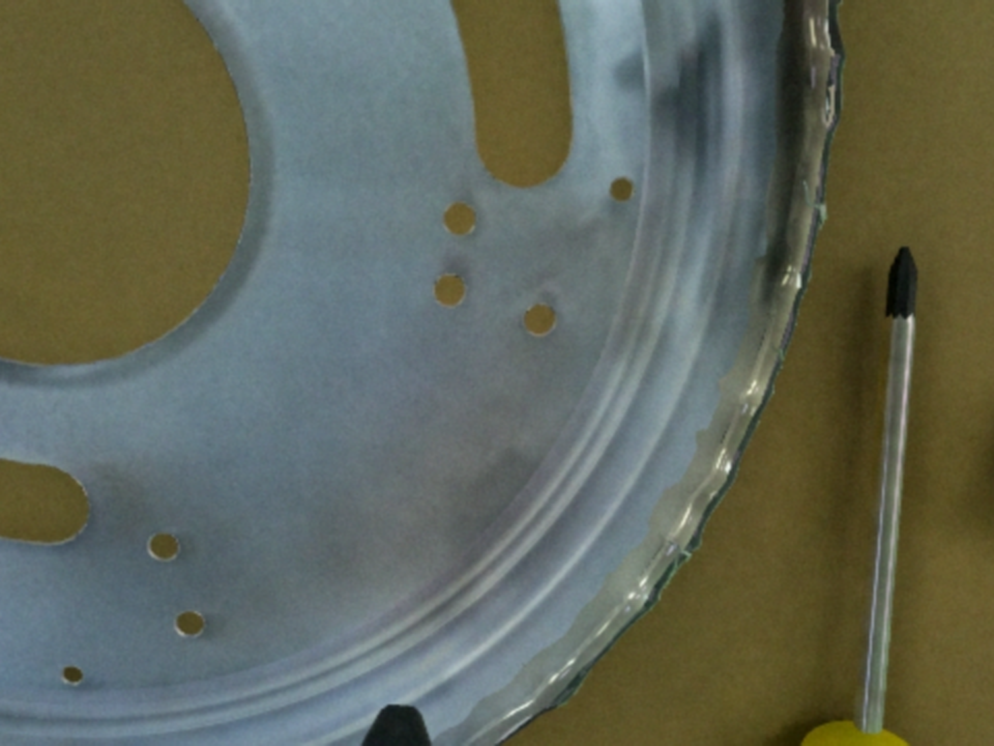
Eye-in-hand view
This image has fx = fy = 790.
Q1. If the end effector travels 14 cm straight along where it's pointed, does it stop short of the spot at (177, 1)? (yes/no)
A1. no

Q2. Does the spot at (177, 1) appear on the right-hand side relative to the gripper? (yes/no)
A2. no

